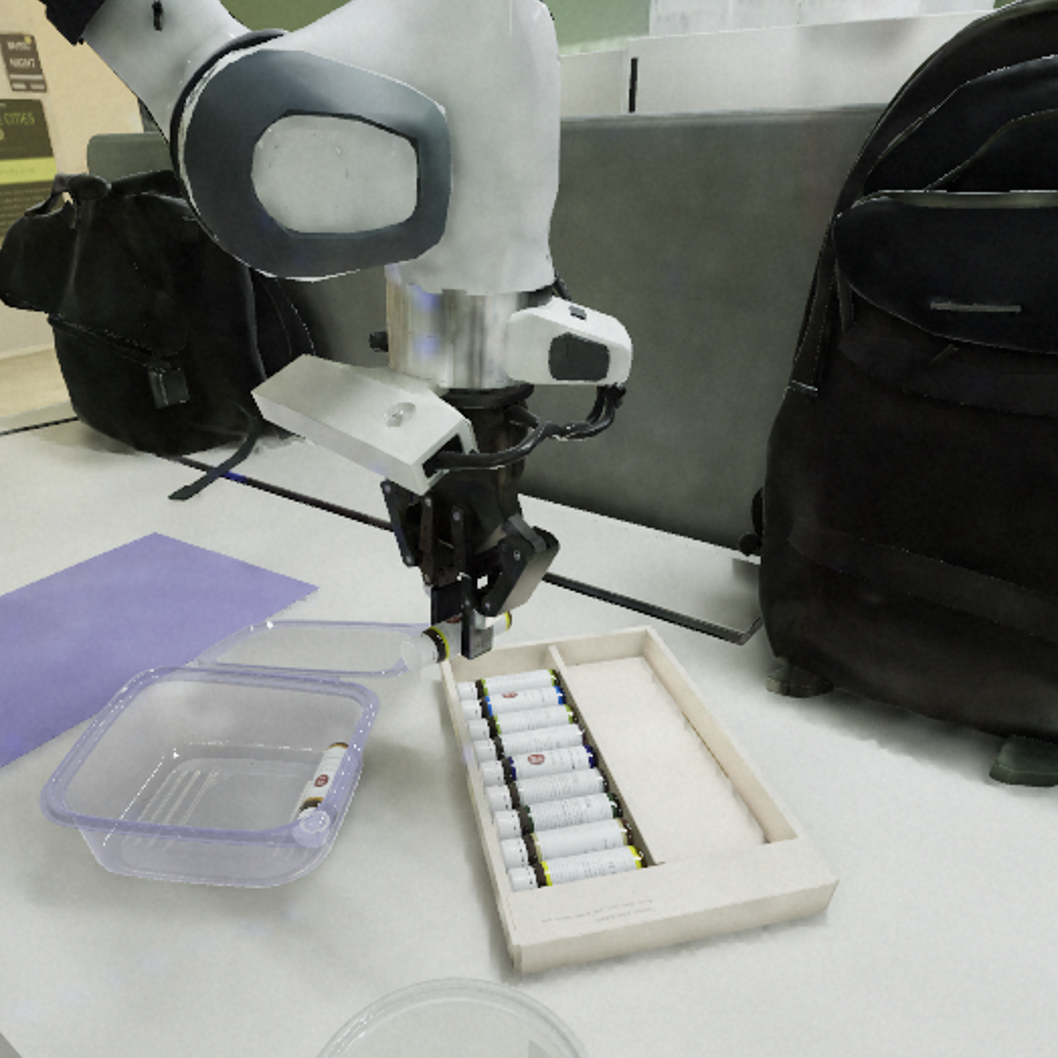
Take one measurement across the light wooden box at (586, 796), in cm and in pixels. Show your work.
Actual size ≈ 18.5 cm
Edge pixels: (477, 822), (752, 757)
Size in the image = √((752 - 477)² + (822 - 757)²) = 283 px
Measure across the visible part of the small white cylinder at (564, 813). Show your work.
Actual size ≈ 6.4 cm
Edge pixels: (520, 822), (620, 802)
Size in the image = √((620 - 520)² + (822 - 802)²) = 102 px
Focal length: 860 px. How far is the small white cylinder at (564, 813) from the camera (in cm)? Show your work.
Depth = focal length × actual size / size in the image = 860 × 6.4 / 102 = 54.0 cm
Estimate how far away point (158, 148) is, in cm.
124.1
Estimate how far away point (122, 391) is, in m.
1.19
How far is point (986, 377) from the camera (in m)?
0.56
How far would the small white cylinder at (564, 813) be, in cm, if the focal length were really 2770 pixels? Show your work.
Depth = focal length × actual size / size in the image = 2770 × 6.4 / 102 = 173.8 cm
